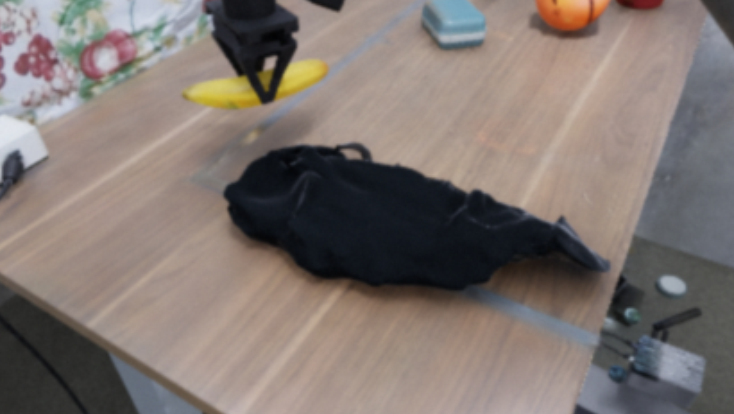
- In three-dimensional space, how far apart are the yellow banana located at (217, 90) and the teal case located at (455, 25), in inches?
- 17.4 inches
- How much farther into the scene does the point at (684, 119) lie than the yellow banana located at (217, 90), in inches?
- 38.3 inches
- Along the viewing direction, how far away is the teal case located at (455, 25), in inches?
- 35.4 inches
